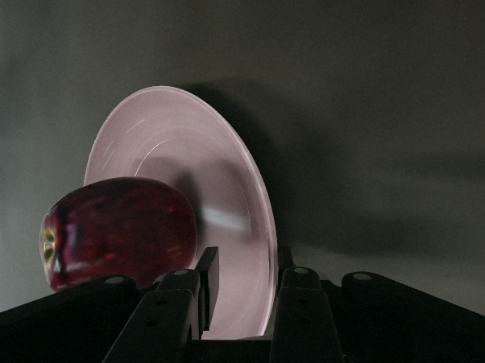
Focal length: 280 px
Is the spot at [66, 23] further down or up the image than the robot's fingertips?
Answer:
up
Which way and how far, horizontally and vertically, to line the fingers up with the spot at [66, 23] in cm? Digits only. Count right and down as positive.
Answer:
[-20.6, -20.8]
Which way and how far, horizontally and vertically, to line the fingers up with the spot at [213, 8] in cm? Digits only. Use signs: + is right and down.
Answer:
[-2.4, -15.2]
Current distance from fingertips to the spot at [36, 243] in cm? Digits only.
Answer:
41.7
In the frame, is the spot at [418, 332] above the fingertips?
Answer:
no
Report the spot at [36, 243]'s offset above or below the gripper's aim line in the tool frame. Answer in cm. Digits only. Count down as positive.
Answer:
5.9
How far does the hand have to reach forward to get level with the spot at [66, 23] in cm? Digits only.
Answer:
18.8
